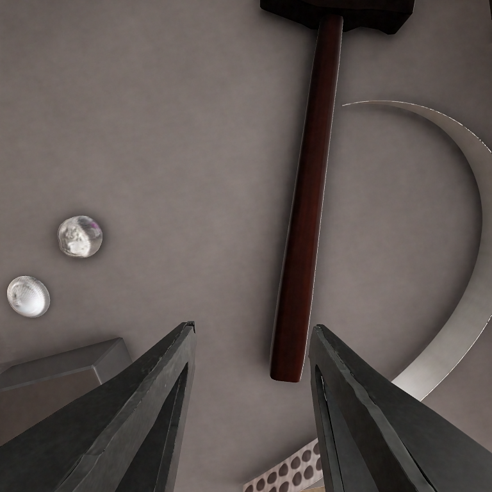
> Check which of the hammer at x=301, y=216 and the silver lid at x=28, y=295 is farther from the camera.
Farther: the silver lid
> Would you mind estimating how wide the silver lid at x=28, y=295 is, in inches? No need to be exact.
About 1 in.
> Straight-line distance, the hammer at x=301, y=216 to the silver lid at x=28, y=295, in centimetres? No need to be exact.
I'd say 19 cm.
